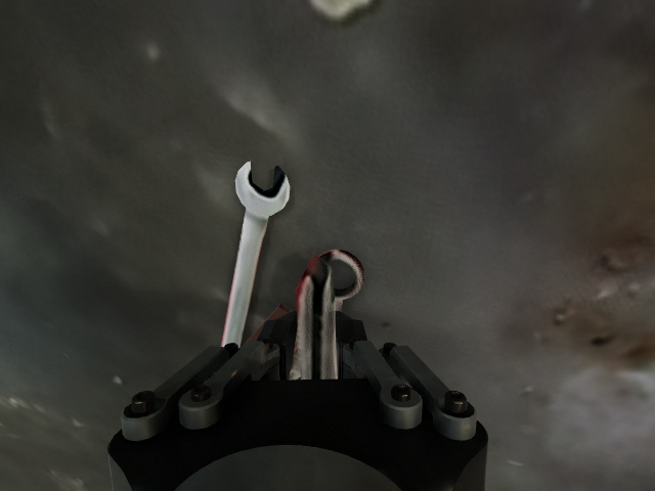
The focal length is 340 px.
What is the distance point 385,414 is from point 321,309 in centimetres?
10.1

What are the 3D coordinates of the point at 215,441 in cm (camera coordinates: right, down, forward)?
(-2.7, 4.7, 8.3)

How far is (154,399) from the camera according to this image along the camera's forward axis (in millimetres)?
85

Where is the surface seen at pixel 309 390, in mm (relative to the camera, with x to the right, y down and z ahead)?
(-5, 44, 103)

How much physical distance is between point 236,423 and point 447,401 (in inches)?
2.11

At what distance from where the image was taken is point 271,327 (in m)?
0.157

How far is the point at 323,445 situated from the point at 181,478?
0.031 metres

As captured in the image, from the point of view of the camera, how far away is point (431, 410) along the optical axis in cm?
9.1

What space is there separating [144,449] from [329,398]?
47mm

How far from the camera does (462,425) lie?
0.264ft

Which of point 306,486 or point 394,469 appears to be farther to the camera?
point 394,469

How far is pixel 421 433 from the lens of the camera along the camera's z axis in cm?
8.4

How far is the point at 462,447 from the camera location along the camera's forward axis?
0.079 meters

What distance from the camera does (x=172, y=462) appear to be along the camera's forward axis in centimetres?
7.6

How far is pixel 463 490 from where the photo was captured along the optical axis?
2.94 inches

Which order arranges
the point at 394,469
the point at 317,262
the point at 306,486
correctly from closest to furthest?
the point at 306,486, the point at 394,469, the point at 317,262

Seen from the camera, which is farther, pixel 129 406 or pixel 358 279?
pixel 358 279
